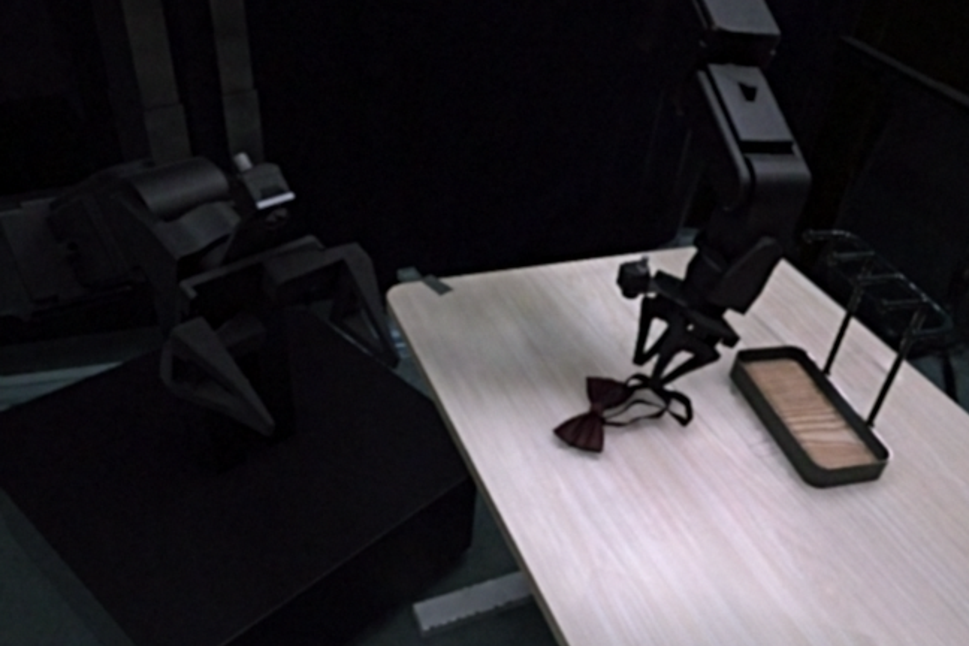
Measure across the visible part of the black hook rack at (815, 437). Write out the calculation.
Physical span ≈ 22.2 cm
Edges: (785, 457), (892, 266)
Span in pixels = √((892 − 785)² + (457 − 266)²) = 219 px
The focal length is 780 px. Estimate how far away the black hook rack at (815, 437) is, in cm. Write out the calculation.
Depth = focal length × physical span / span in pixels = 780 × 22.2 / 219 = 79.1 cm
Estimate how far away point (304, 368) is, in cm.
144.1
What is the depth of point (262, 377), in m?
1.188
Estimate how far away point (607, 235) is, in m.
2.068
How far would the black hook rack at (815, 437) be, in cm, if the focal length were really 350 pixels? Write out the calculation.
Depth = focal length × physical span / span in pixels = 350 × 22.2 / 219 = 35.5 cm
